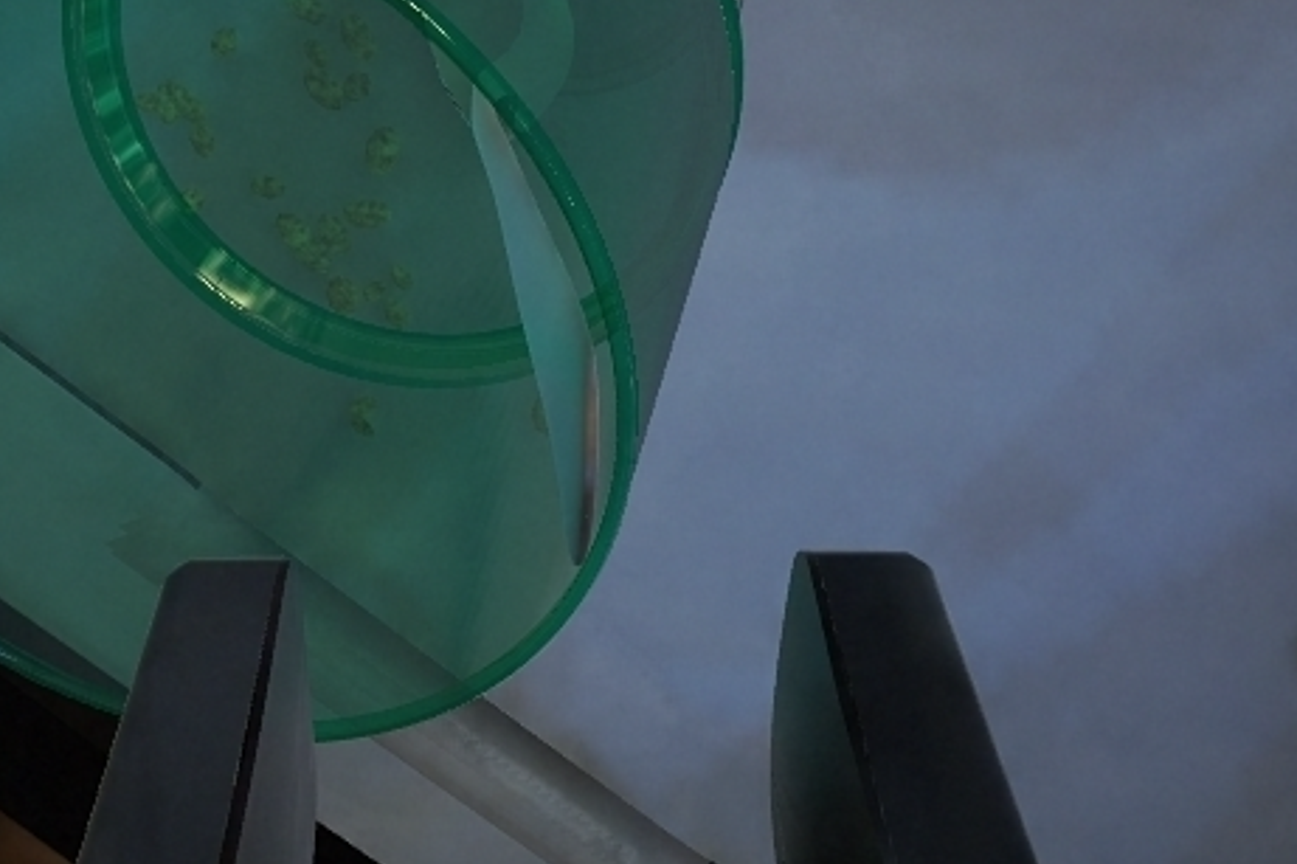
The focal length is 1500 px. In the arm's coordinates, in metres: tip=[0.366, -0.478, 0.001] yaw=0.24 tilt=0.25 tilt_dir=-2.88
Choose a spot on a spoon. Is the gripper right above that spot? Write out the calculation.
Spoon: at (535, 268)
Going straight down, the gripper lands at: (629, 400)
Error right in the image: about -0.011 m
Error up in the image: about -0.002 m
Image right, in the arm's axes = (cos(yaw), sin(yaw)) = (cos(0.24), sin(0.24)) = (0.971, 0.238)
Image up, in the arm's axes = (-sin(yaw), cos(yaw)) = (-0.238, 0.971)
Move = error right * image right + error up * image up = -0.011 * (0.971, 0.238) + (-0.002) * (-0.238, 0.971) = (-0.010, -0.005) m
New position = tip + move = (0.366, -0.478) + (-0.010, -0.005) = (0.356, -0.483) m
Distance to move = sqrt((-0.010)^2 + (-0.005)^2) = 0.011 m
Lined up (within 0.02 m)? 0.011 < 0.02, so yes
